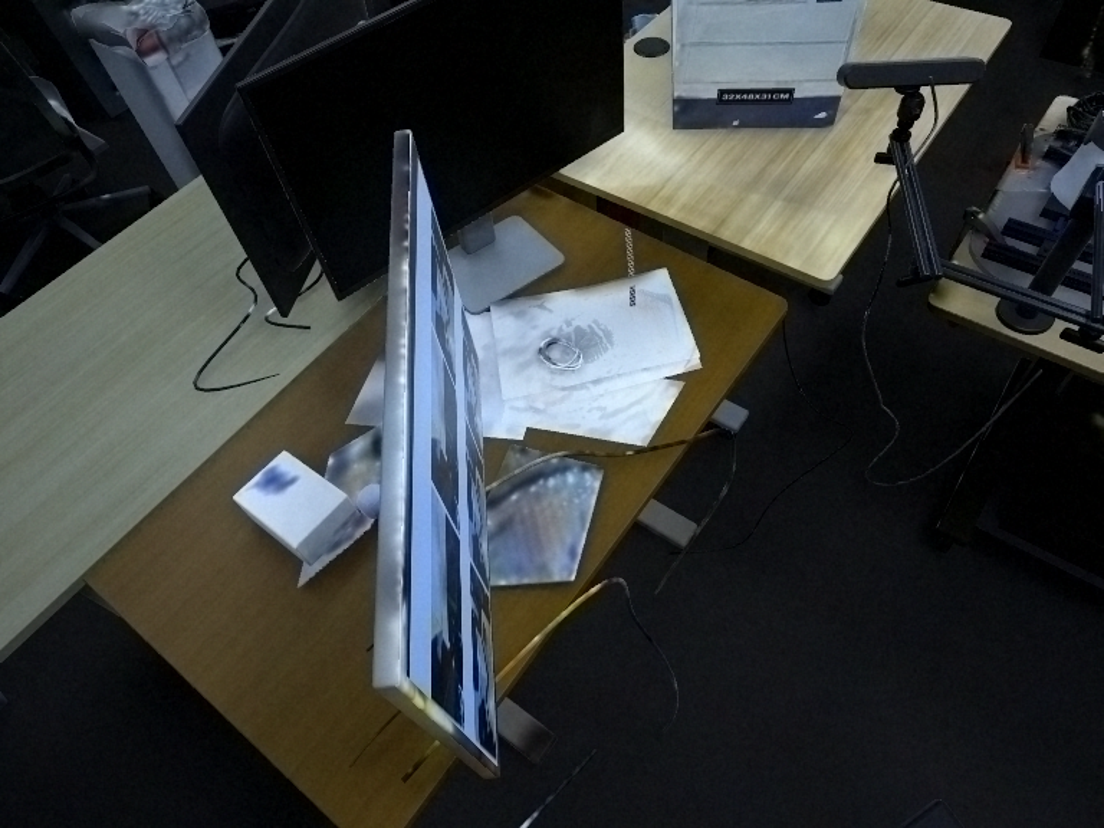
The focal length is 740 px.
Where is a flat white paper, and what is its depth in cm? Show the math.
Pixel: (659, 331)
Edges: (496, 351), (684, 314)
Apparent size = √((684 - 496)² + (351 - 314)²) = 192 px
True size ≈ 32.4 cm
Distance from the camera = focal length · true size / apparent size = 740 · 32.4 / 192 = 124.9 cm
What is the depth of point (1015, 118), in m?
2.639
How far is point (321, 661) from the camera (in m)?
0.969
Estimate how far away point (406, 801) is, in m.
0.868
